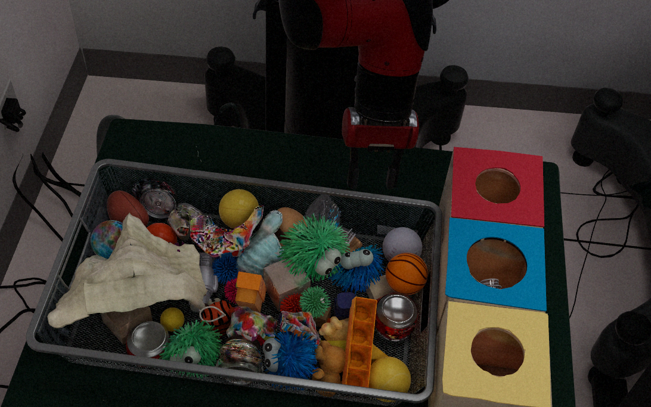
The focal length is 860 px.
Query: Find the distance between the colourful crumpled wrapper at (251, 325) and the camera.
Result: Approx. 1.13 m
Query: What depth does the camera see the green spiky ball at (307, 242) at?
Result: Approx. 1.20 m
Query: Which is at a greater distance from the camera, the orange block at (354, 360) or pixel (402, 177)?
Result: Pixel (402, 177)
